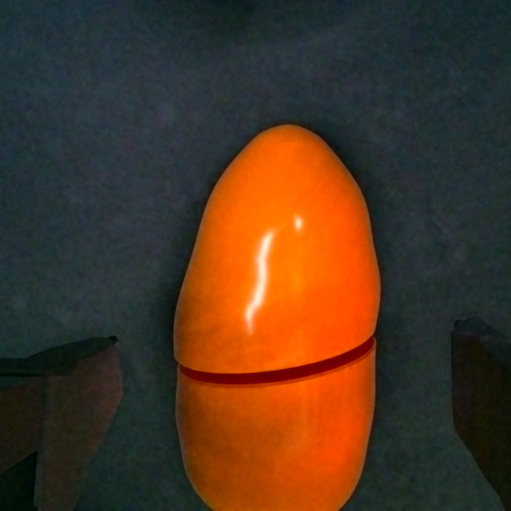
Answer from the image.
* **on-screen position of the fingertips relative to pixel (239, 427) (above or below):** Above.
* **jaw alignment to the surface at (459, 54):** 3.4 cm to the right; 5.0 cm up.
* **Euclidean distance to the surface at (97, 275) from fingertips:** 4.4 cm.
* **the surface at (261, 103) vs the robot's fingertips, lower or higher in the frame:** Higher.
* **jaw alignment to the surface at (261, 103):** 0.3 cm to the left; 4.2 cm up.
